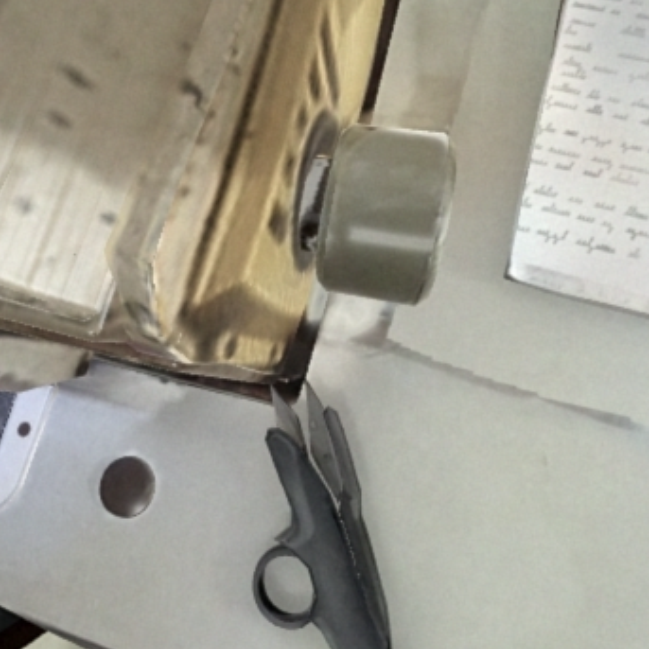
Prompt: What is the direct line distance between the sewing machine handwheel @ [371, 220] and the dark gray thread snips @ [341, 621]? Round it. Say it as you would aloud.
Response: sixteen centimetres

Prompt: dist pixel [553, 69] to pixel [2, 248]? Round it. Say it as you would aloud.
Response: twenty-four centimetres

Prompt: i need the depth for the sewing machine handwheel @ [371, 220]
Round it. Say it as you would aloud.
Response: fourteen centimetres

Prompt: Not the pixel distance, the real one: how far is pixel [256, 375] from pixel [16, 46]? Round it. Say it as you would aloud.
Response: fourteen centimetres

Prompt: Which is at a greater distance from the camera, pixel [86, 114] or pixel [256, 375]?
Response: pixel [256, 375]

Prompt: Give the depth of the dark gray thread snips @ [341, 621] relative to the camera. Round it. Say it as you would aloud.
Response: twenty centimetres

